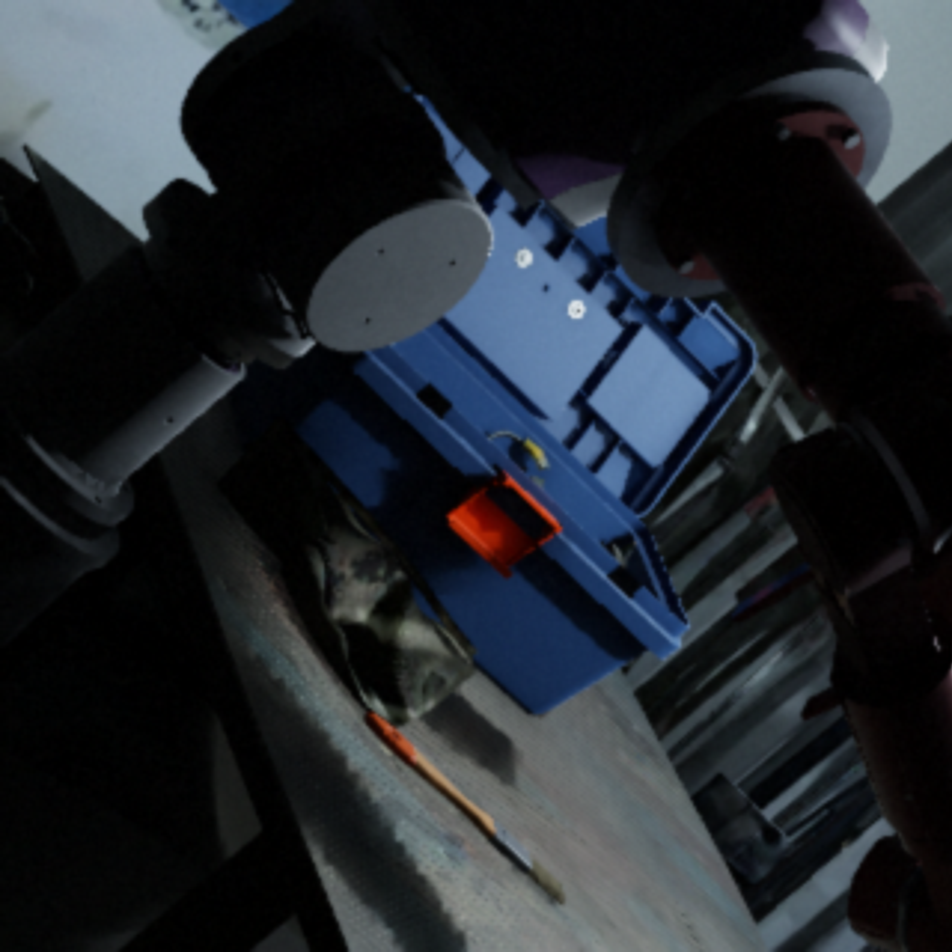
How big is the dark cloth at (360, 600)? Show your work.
Real size ≈ 20.3 cm
Edges: (247, 449), (437, 703)
Size in the image = √((437 - 247)² + (703 - 449)²) = 317 px
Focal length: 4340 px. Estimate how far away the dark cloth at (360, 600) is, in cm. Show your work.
Depth = focal length · real size / size in the image = 4340 · 20.3 / 317 = 277.9 cm
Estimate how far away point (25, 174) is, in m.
3.480
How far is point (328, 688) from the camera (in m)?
2.674
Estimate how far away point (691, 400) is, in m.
3.184
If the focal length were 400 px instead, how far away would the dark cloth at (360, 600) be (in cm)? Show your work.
Depth = focal length · real size / size in the image = 400 · 20.3 / 317 = 25.6 cm
